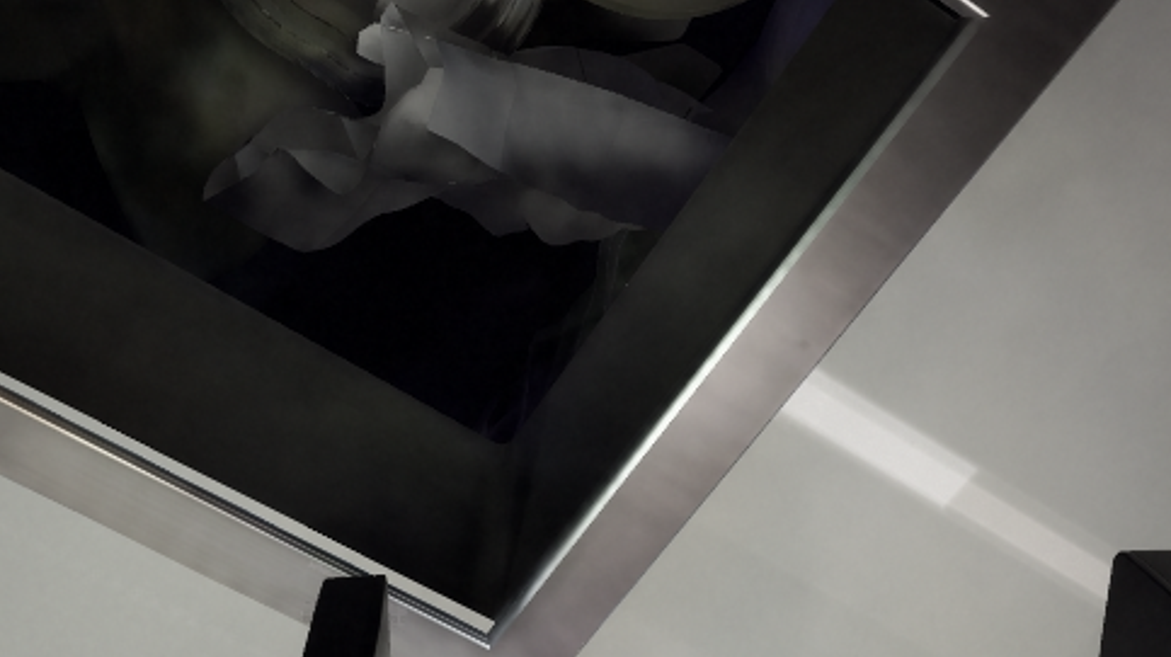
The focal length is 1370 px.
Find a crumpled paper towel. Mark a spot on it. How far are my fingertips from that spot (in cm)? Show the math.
Where the fingertips would meet: pixel (730, 594), depth ~ 17.3 cm
Crumpled paper towel: pixel (563, 112), depth ~ 40.9 cm
Forward = object depth - fingertip depth = 40.9 - 17.3 = 23.6 cm
Right of the fingertips ~ -2.5 cm
Down from the fingertips ~ -11.4 cm
Total distance = sqrt(forward**2 + right**2 + down**2) = sqrt(23.6**2 + (-2.5)**2 + (-11.4)**2) = 26.3 cm
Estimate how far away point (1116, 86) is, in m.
0.227
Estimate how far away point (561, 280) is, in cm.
60.6
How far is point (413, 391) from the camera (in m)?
0.626
